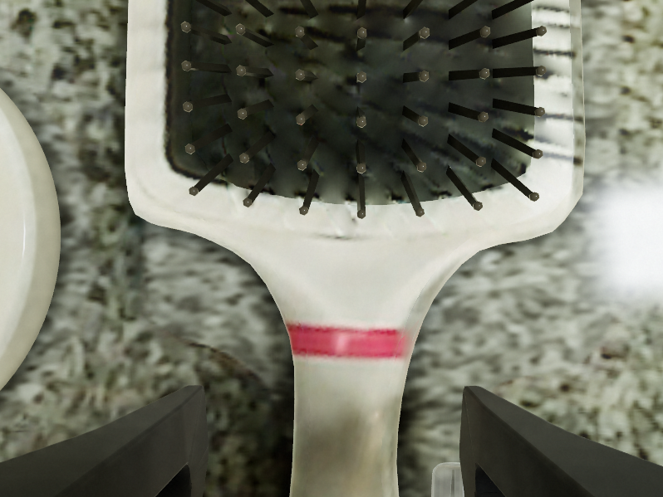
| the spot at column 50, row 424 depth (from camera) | 14.6 cm |
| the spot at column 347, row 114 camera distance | 13.1 cm |
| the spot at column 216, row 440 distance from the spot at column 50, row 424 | 3.2 cm |
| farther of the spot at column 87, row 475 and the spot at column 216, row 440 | The spot at column 216, row 440 |
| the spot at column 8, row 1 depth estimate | 15.1 cm |
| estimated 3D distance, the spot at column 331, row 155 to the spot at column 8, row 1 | 7.5 cm |
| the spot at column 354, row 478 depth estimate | 13.2 cm |
